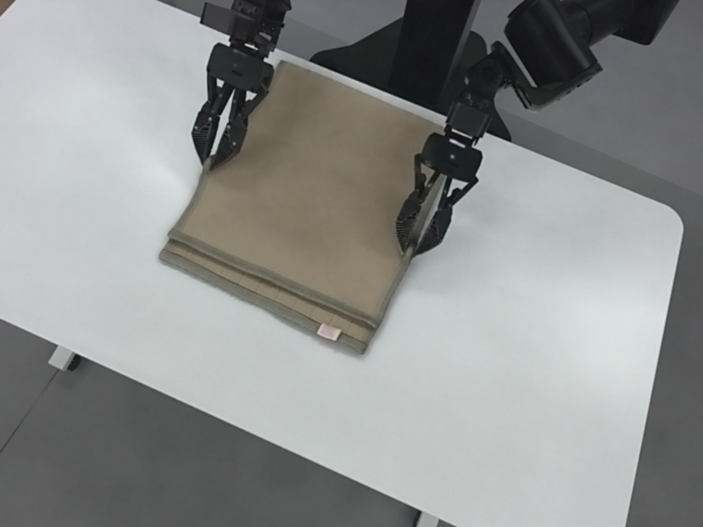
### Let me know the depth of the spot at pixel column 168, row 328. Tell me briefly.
79.0 cm from the camera.

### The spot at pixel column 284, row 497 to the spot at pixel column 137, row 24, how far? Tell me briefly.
My estimate is 113.0 cm.

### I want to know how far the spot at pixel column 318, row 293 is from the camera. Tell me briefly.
81.7 cm or so.

